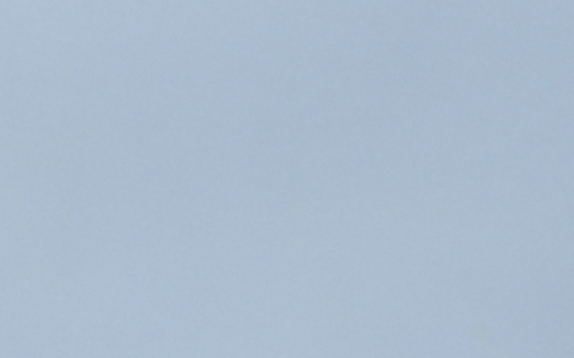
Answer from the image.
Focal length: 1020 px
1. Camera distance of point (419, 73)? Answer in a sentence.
Point (419, 73) sits about 8.7 inches away.
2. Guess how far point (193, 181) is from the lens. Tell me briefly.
Roughly 8.5 inches.
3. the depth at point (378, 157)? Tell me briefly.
Roughly 8.4 inches from the viewpoint.
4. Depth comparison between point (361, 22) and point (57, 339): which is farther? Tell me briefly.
Point (361, 22), by depth.
